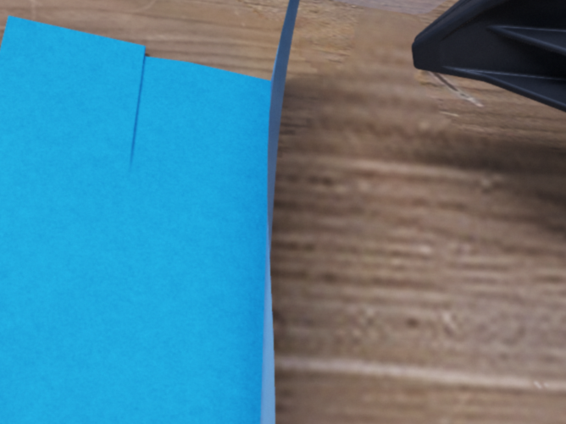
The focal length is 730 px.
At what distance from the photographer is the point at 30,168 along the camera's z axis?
326 mm

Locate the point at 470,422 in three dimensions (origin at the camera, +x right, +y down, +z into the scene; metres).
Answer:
(0.083, 0.093, 0.326)

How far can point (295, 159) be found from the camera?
1.199 feet

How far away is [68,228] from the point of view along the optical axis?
0.320 metres

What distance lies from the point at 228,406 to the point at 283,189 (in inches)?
4.31

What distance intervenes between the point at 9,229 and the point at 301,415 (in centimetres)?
15.0

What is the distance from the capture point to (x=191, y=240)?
0.331 m

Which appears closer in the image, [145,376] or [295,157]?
[145,376]

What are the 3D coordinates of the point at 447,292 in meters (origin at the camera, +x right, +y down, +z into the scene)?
(0.078, 0.038, 0.352)

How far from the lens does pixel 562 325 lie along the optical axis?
35.9 cm

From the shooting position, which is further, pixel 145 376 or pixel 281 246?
pixel 281 246

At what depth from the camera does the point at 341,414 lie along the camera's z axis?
314mm

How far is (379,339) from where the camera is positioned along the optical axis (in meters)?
0.333

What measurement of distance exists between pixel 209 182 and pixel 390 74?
12.5cm

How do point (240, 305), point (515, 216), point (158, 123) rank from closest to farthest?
point (240, 305) < point (158, 123) < point (515, 216)

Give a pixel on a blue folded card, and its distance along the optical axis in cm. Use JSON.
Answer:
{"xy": [77, 139], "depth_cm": 33.7}

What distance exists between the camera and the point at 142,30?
37.9 cm

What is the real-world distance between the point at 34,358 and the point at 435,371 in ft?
0.577
